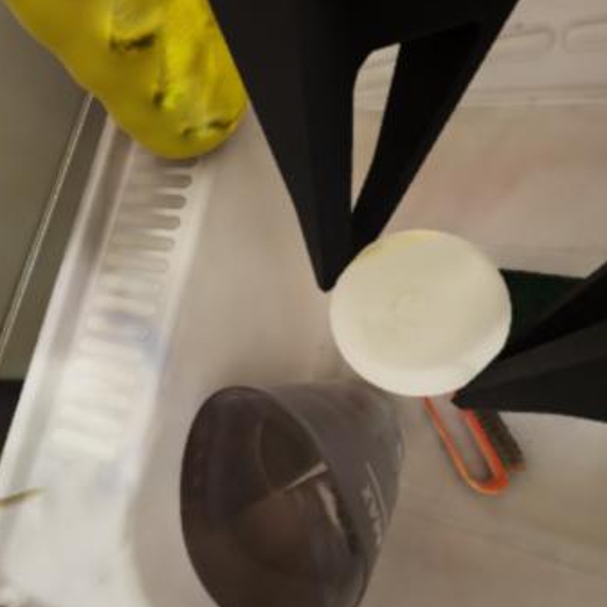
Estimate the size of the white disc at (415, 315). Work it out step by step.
Physical size ≈ 4.2 cm
Edges: (358, 373), (480, 251)
Apparent size = √((480 - 358)² + (373 - 251)²) = 173 px
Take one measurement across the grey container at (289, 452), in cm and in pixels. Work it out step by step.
Physical size ≈ 9.9 cm
Edges: (180, 515), (392, 515)
Apparent size = 392 - 180 = 212 px
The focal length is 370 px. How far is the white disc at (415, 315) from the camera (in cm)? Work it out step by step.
Distance from the camera = focal length × physical size / apparent size = 370 × 4.2 / 173 = 9.0 cm
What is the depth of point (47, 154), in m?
0.27
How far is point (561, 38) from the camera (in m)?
0.21
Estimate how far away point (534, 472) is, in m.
0.31
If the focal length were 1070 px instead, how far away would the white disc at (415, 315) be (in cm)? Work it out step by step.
Distance from the camera = focal length × physical size / apparent size = 1070 × 4.2 / 173 = 26.0 cm
